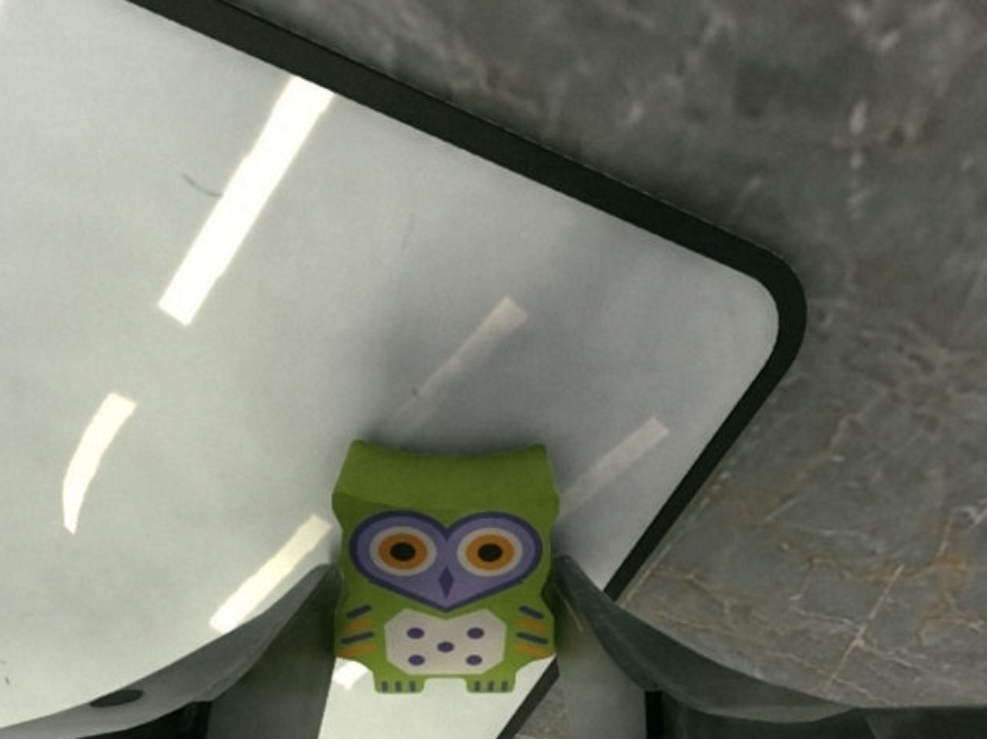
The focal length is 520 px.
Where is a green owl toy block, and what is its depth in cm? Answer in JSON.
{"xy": [472, 520], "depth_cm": 11.3}
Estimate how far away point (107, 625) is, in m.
0.163
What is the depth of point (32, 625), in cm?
16.3
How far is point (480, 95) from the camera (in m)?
0.094
